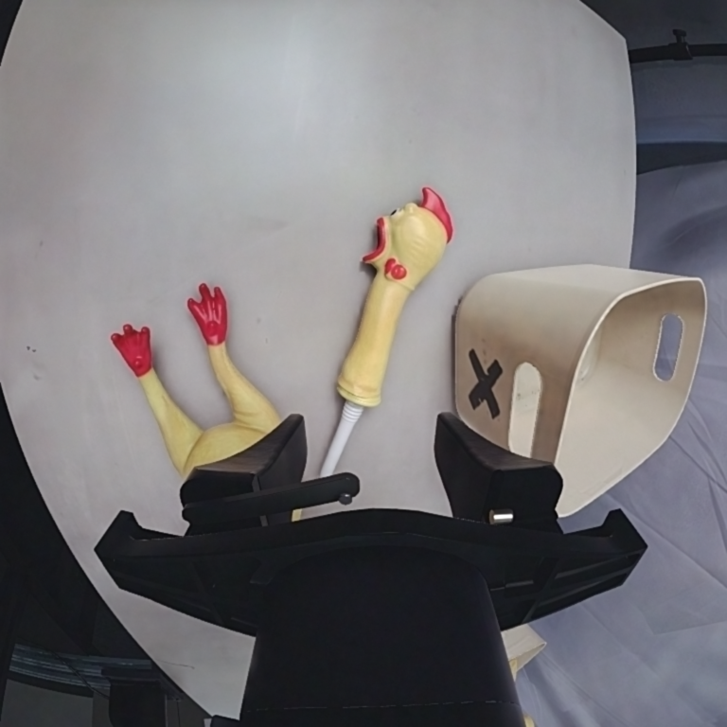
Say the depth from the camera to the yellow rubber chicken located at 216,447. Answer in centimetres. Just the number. 22
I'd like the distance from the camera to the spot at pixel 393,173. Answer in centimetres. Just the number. 24
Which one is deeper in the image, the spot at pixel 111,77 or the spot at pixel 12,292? spot at pixel 12,292
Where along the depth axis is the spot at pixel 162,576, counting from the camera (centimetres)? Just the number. 8
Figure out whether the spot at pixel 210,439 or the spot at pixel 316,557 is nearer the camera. spot at pixel 316,557
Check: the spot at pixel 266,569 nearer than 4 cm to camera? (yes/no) No.
